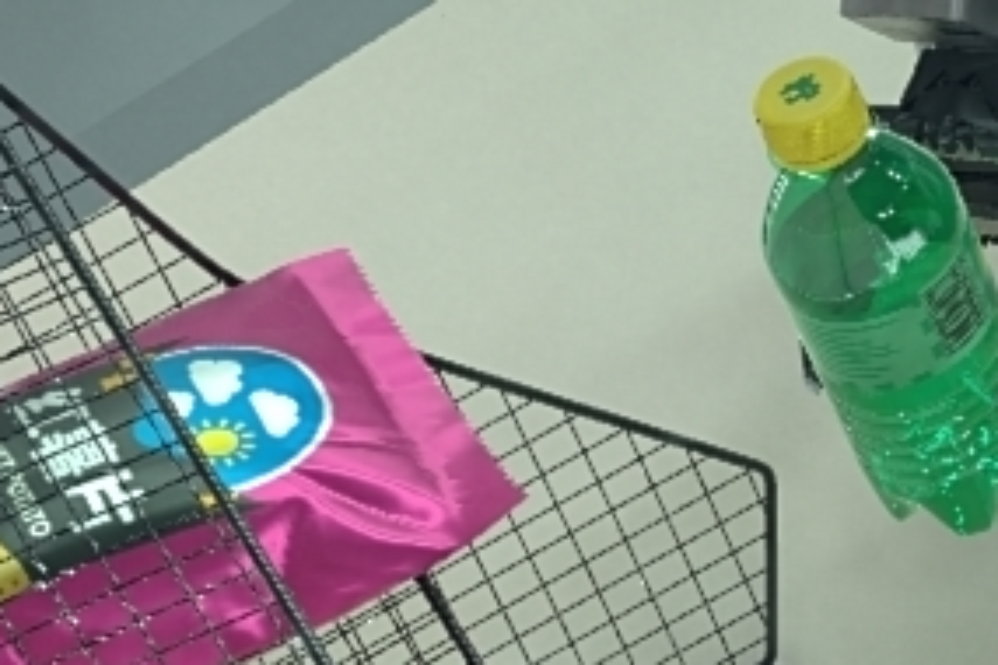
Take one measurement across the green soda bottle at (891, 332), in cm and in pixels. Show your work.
True size ≈ 5.7 cm
Opposite edges: (815, 367), (997, 285)
Size in the image = √((997 - 815)² + (367 - 285)²) = 200 px
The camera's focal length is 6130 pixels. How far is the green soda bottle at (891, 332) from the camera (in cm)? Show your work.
Depth = focal length × true size / size in the image = 6130 × 5.7 / 200 = 174.7 cm
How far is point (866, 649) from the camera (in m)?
1.806
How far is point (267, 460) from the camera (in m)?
1.539
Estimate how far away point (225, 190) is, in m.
2.012
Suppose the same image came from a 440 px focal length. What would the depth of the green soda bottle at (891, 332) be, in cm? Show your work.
Depth = focal length × true size / size in the image = 440 × 5.7 / 200 = 12.5 cm
